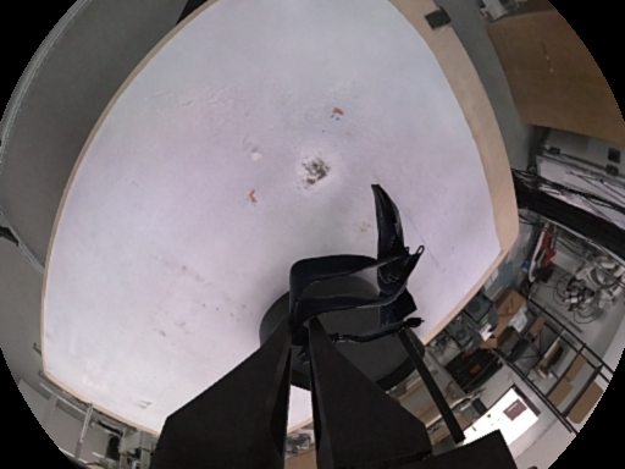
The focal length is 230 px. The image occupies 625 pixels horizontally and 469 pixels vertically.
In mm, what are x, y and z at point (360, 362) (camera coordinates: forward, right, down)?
(302, 72, 192)

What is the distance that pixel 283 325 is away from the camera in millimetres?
85

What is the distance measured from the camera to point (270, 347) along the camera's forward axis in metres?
0.07

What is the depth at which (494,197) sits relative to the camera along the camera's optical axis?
286 millimetres

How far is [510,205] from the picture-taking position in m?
0.31

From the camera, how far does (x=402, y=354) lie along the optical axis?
331mm

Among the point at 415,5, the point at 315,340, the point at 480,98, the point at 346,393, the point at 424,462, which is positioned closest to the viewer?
the point at 424,462

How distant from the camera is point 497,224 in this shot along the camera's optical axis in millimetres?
314

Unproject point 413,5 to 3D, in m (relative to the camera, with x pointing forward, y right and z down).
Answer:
(0.147, 0.114, -0.259)

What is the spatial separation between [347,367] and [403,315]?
92 mm

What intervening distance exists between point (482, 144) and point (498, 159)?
0.06m

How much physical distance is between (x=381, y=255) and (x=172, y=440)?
98 millimetres

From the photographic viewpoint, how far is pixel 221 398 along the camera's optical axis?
0.128ft

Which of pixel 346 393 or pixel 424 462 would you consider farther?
pixel 346 393

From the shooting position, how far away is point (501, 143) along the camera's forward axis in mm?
250

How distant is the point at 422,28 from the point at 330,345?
307mm

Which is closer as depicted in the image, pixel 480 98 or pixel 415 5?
pixel 415 5
